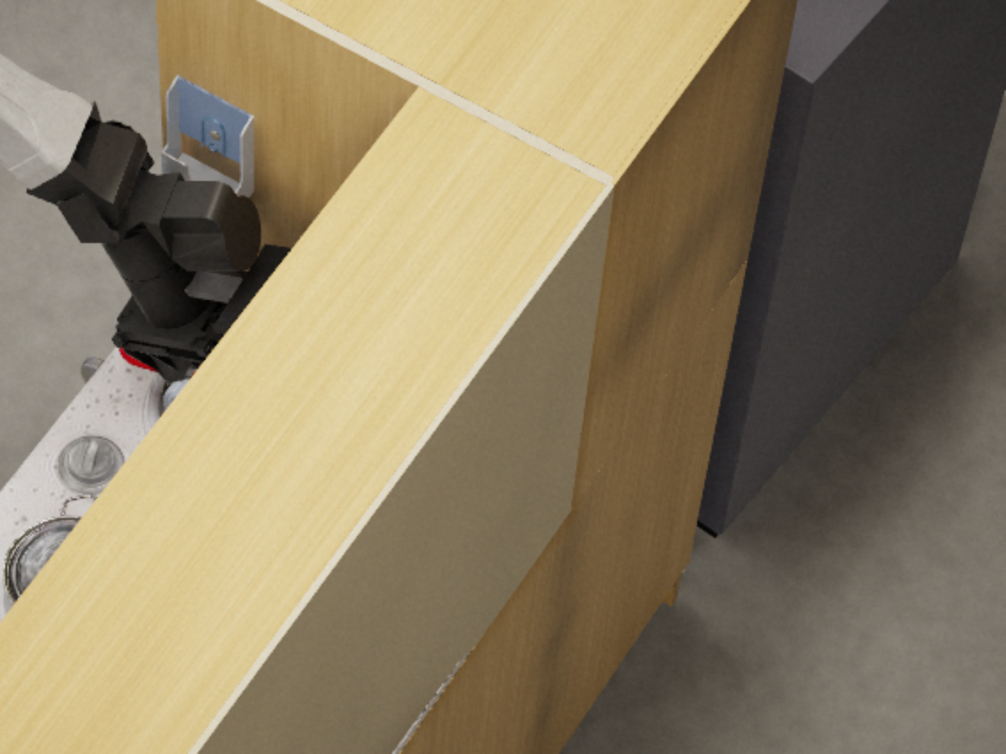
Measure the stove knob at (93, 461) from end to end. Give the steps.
Actual size ≈ 3.7 cm
Opposite edges: (67, 461), (114, 461)
Size in pixels = 114 - 67 = 47 px
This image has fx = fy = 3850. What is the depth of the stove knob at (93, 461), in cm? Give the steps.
Distance = focal length · actual size / size in pixels = 3850 · 3.7 / 47 = 303.1 cm
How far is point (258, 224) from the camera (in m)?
2.925
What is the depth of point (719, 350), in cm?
330.2
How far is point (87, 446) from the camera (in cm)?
306.9
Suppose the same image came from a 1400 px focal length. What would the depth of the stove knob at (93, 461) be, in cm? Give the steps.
Distance = focal length · actual size / size in pixels = 1400 · 3.7 / 47 = 110.2 cm
